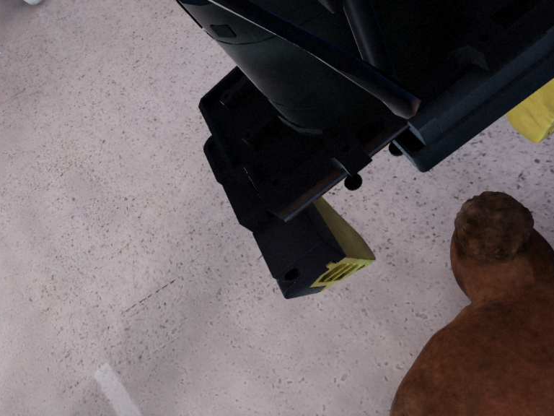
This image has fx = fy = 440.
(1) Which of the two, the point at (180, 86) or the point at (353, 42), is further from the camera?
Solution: The point at (180, 86).
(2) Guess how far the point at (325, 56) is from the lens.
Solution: Roughly 6.1cm.
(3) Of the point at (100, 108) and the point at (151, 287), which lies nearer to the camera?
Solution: The point at (151, 287).
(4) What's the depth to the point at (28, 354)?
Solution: Roughly 39.0cm.
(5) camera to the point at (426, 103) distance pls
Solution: Roughly 11.1cm.
